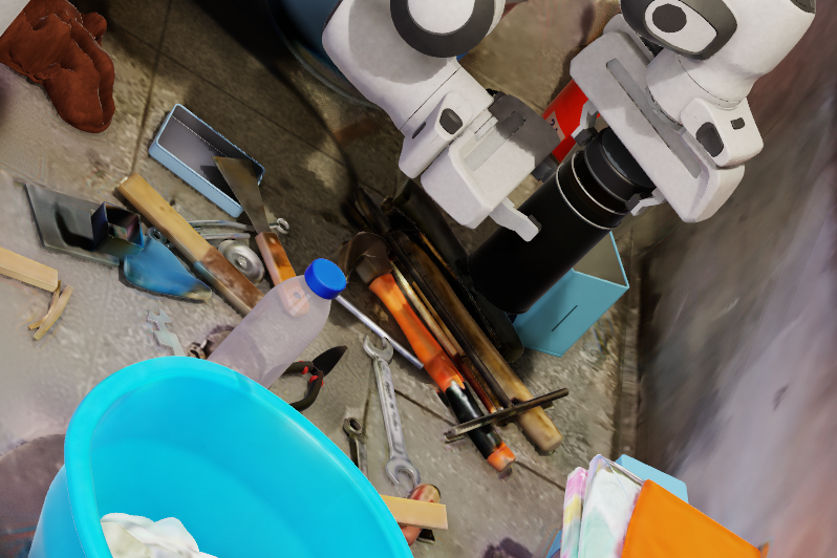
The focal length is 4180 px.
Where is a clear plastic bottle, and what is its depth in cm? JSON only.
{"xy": [288, 320], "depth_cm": 399.0}
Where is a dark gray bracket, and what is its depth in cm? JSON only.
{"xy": [61, 229], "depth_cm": 407.7}
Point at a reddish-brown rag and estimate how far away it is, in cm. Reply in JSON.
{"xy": [83, 98], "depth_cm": 419.7}
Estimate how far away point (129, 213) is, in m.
4.12
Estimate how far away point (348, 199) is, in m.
4.43
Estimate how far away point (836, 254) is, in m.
4.24
